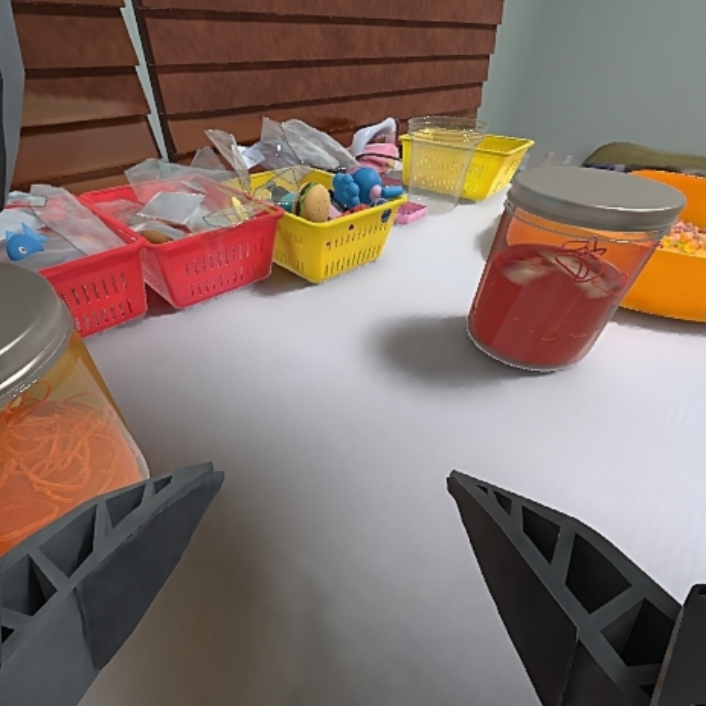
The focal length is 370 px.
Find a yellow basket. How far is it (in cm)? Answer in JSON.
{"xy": [296, 253], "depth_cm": 32.4}
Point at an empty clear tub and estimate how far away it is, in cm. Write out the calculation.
Location: (438, 185)
Endpoints: (448, 117), (448, 211)
Apparent span = 211 − 117 = 94 px
True span ≈ 11.3 cm
Distance from the camera = focal length × true span / apparent span = 370 × 11.3 / 94 = 44.5 cm
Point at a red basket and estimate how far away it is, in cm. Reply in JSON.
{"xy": [261, 234], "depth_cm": 30.0}
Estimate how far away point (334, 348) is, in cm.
26.6
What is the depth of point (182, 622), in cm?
14.1
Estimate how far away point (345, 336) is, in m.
0.277
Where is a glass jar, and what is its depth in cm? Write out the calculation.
Location: (540, 322)
Endpoints: (538, 370), (583, 228)
Apparent span = √((583 − 538)² + (370 − 228)²) = 149 px
True span ≈ 8.6 cm
Distance from the camera = focal length × true span / apparent span = 370 × 8.6 / 149 = 21.4 cm
